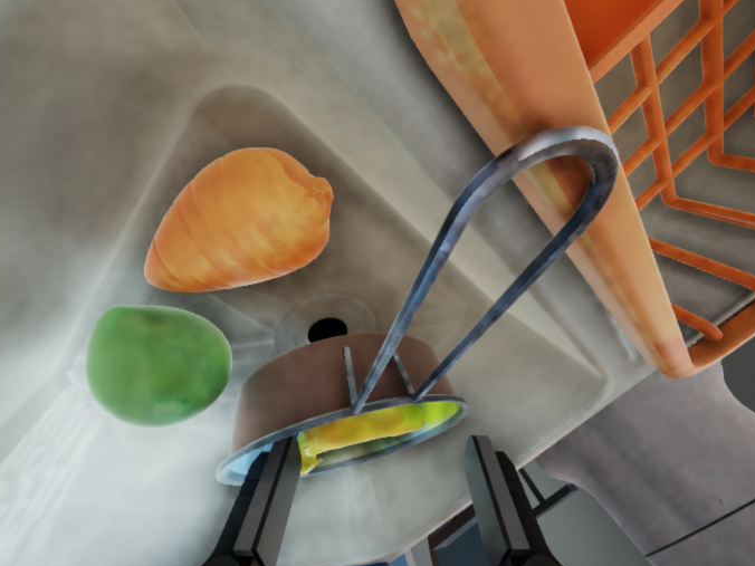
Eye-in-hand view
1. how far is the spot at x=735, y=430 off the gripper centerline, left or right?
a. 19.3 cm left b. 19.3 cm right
b
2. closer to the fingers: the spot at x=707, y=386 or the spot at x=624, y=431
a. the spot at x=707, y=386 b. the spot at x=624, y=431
b
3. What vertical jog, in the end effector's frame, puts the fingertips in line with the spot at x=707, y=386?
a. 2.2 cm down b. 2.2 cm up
a
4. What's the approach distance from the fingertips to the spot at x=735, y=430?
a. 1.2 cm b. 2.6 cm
b
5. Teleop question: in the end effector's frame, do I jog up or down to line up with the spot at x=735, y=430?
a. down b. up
a
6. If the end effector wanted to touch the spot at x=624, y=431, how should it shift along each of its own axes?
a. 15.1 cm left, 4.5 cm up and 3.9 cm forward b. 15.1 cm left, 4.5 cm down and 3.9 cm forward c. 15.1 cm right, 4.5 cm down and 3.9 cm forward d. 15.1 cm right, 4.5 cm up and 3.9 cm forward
c
